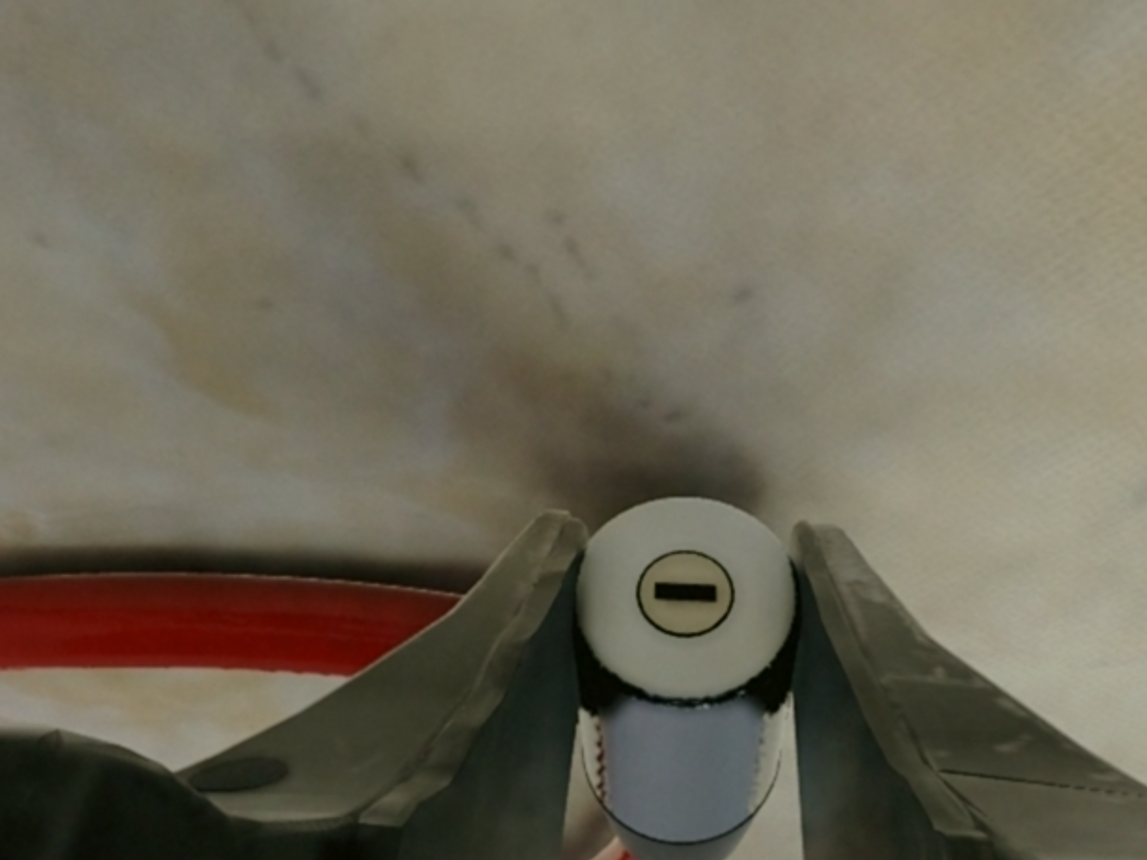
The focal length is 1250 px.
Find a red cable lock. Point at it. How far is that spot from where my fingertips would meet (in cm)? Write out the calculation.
Where the fingertips would meet: pixel (687, 510), depth ≈ 14.0 cm
Red cable lock: pixel (679, 633), depth ≈ 12.7 cm
Ahead = object depth − fingertip depth = 12.7 − 14.0 = -1.3 cm
Right of the fingertips ≈ -0.1 cm
Down from the fingertips ≈ 1.1 cm
Total distance = √(ahead² + right² + down²) = √((-1.3)² + (-0.1)² + 1.1²) = 1.7 cm
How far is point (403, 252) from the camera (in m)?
0.126
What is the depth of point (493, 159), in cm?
11.7
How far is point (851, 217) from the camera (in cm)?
12.1
